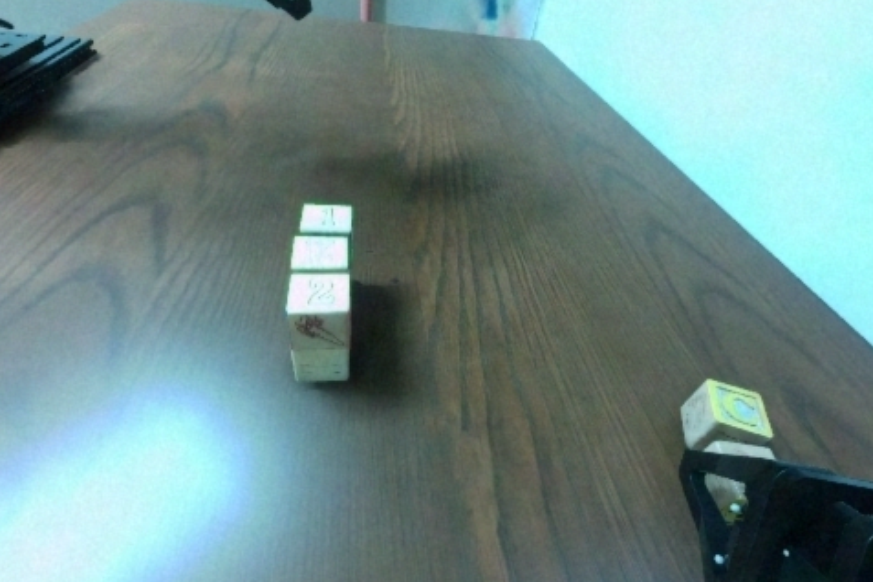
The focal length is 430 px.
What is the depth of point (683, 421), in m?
0.259
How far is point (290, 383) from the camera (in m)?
0.247
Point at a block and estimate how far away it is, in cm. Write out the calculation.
Position in the image: (330, 262)
Edge pixels: (293, 255), (347, 255)
Apparent span = 347 − 293 = 54 px
Physical span ≈ 2.9 cm
Depth = focal length × physical span / apparent span = 430 × 2.9 / 54 = 23.1 cm
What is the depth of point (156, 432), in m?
0.217
